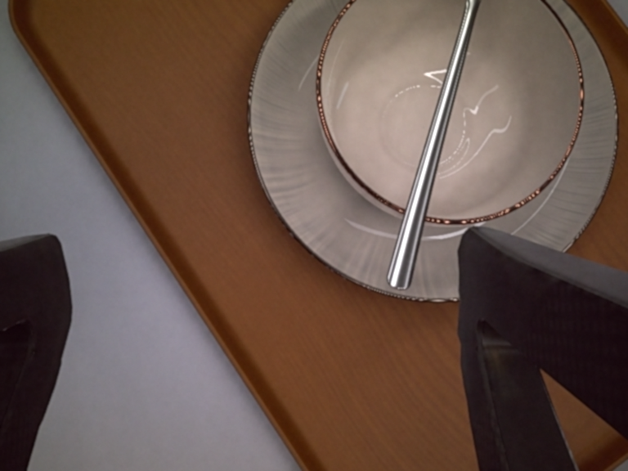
The z-distance from the camera to the silver metal spoon located at (399, 272) is 10.6 inches.
The Euclidean distance from the silver metal spoon located at (399, 272) to point (113, 307) measures 6.1 inches.
As the crow flies, point (369, 450) to point (391, 110) is 6.7 inches.
The real-world distance between point (76, 204) and point (144, 414) is approximately 4.4 inches.
The distance from the camera to point (61, 119) is 13.9 inches.
A straight line from point (61, 119) to point (616, 33) would be 11.6 inches long.
Along the camera's viewing axis, point (616, 33) is 14.1 inches out.
